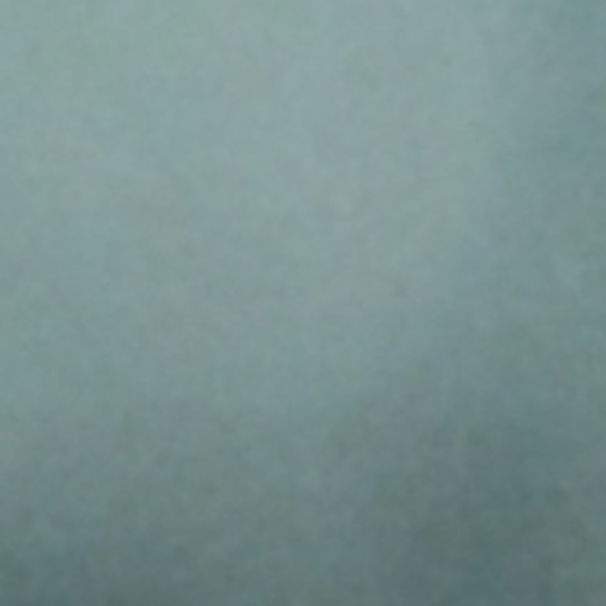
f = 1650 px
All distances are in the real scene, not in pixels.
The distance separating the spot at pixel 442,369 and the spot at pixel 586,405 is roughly 0.01m.
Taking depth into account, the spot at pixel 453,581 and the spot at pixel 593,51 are 0.04m apart.
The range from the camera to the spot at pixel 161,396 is 0.11m.
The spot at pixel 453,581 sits 0.11m from the camera.
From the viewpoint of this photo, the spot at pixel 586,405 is 0.11m away.
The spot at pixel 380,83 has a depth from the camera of 0.10m.
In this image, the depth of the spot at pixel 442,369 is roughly 0.11m.
